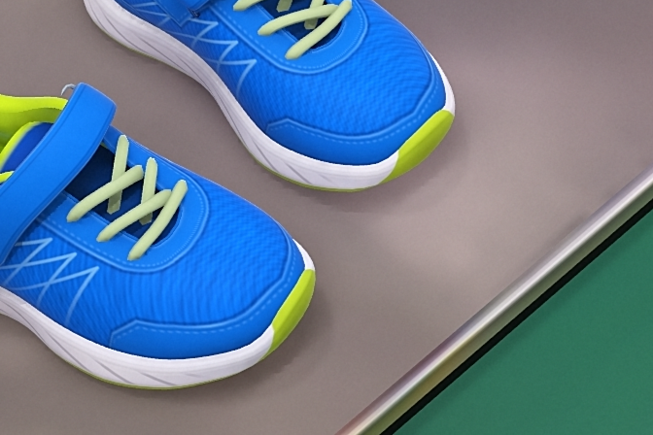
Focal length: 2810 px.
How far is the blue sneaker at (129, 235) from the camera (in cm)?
98.3
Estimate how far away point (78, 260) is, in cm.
96.1
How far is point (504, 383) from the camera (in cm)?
101.5
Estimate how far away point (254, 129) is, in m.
1.035
